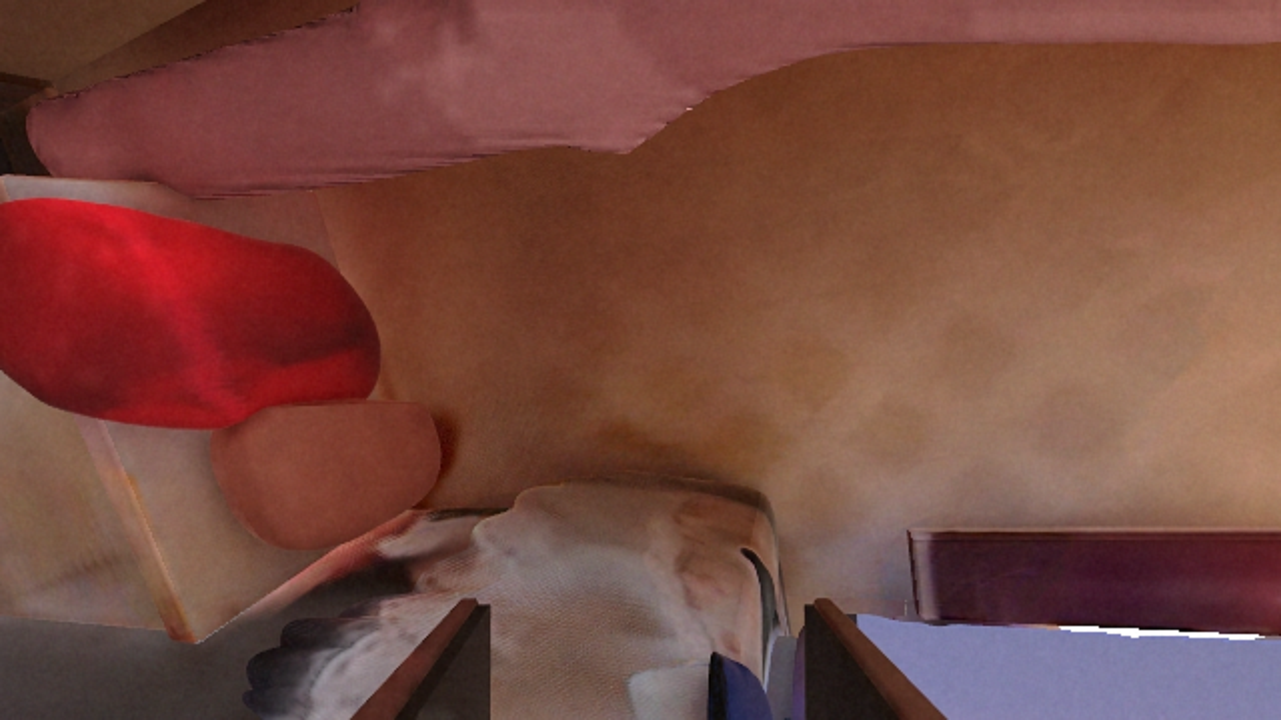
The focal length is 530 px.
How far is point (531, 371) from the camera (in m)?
0.47
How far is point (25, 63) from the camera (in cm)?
52.8
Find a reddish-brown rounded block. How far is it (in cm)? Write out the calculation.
Pixel: (313, 467)
Edges: (319, 400), (335, 545)
Size in the image = sqrt((335 - 319)**2 + (545 - 400)**2) = 146 px
True size ~ 10.5 cm
Distance = focal length * true size / size in the image = 530 * 10.5 / 146 = 38.1 cm
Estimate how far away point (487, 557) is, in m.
0.32
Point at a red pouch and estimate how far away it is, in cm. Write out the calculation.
Pixel: (167, 329)
Edges: (170, 429), (199, 224)
Size in the image = sqrt((199 - 170)**2 + (429 - 224)**2) = 207 px
True size ~ 12.4 cm
Distance = focal length * true size / size in the image = 530 * 12.4 / 207 = 31.7 cm
